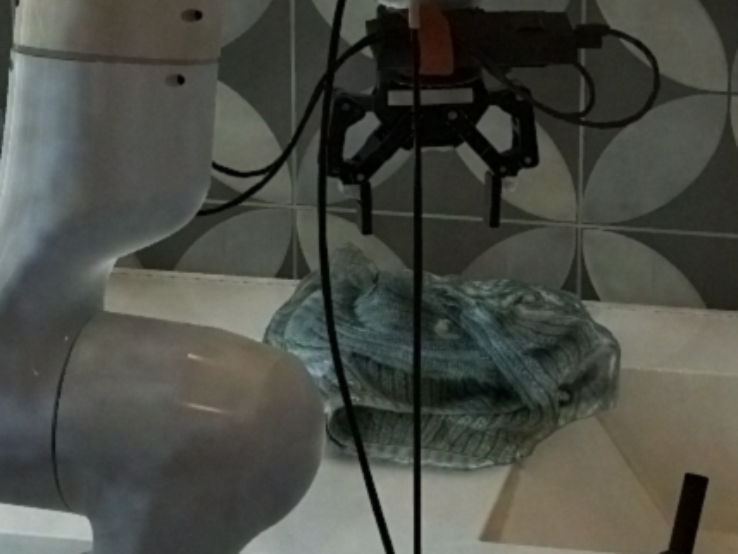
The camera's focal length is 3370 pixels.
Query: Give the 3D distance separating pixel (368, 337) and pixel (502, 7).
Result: 1.0 ft
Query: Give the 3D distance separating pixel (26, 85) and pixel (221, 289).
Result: 3.0 ft
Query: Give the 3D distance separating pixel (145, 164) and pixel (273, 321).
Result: 2.4 ft
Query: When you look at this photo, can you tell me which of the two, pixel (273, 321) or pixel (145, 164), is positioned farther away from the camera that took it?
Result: Pixel (273, 321)
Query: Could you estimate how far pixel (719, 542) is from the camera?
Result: 8.2 ft
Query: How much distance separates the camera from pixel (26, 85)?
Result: 5.7 ft
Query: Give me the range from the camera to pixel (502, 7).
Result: 8.4 ft
